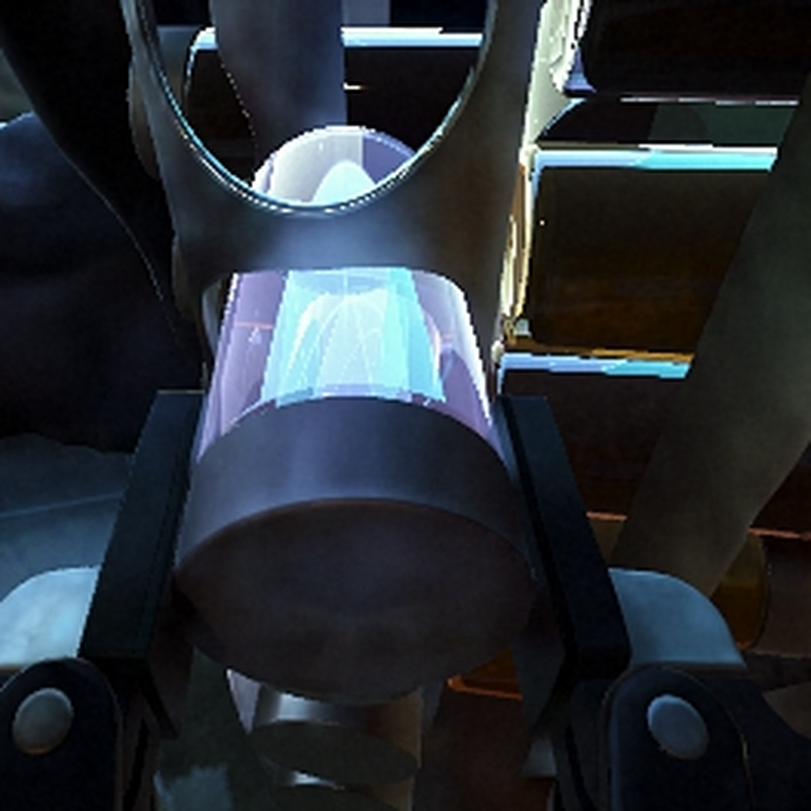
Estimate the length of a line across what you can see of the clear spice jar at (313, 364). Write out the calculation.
True span ≈ 3.8 cm
Edge pixels: (215, 366), (482, 363)
Span in pixels = √((482 - 215)² + (366 - 363)²) = 267 px
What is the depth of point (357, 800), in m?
0.200
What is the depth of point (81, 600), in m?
0.075
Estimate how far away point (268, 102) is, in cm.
16.7
